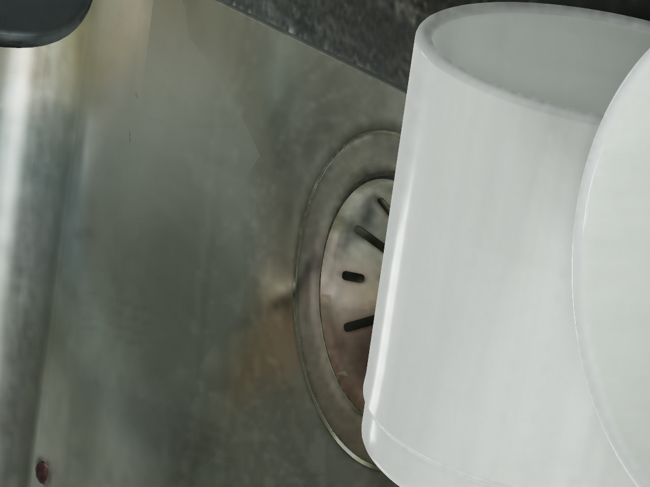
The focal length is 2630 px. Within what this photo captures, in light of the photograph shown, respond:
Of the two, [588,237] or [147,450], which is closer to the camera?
[588,237]

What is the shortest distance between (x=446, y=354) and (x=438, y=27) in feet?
0.206

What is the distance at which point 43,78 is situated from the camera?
109.0 cm

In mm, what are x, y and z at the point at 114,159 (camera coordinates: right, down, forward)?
(-85, -34, 1057)

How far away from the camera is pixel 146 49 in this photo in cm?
103.3

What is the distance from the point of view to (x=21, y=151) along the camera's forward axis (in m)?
1.099

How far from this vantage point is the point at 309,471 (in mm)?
937

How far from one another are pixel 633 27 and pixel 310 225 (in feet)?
1.406

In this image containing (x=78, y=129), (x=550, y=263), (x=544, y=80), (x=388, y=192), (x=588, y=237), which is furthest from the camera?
(x=78, y=129)

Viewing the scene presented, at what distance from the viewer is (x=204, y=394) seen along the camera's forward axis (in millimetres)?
1000

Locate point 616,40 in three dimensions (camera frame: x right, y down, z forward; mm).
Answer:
(57, -40, 516)

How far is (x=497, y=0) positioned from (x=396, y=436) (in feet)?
0.416

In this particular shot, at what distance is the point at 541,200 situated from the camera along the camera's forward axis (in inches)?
18.06

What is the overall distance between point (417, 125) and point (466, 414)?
53 millimetres

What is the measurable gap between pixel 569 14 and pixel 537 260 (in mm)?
71

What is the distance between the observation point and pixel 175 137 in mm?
1016

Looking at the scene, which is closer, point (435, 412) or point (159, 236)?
point (435, 412)

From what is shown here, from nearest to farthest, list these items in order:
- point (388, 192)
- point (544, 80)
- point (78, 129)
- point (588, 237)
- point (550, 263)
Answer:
point (588, 237)
point (550, 263)
point (544, 80)
point (388, 192)
point (78, 129)

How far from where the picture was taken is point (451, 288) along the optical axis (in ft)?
1.553

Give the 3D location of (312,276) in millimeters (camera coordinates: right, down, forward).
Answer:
(-5, 12, 938)

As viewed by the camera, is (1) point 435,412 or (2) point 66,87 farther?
(2) point 66,87

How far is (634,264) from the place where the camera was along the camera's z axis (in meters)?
0.409

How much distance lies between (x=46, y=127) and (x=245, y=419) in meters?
0.187
